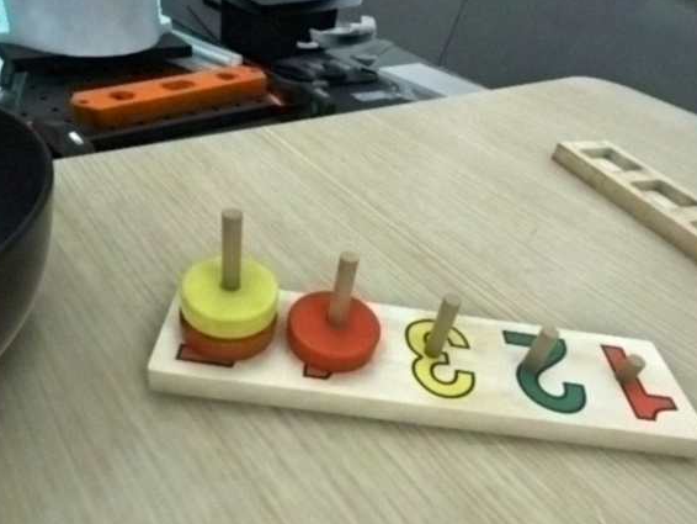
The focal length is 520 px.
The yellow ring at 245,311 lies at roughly 7.1 inches from the camera.
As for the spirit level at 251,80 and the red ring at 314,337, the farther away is the spirit level.
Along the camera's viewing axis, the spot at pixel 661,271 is 12.7 inches out.
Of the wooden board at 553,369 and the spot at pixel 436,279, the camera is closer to the wooden board at 553,369.
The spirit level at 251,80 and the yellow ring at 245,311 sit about 15.7 inches from each other.
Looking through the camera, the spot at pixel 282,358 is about 7.7 inches away.
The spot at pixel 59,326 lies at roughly 7.9 inches from the camera.
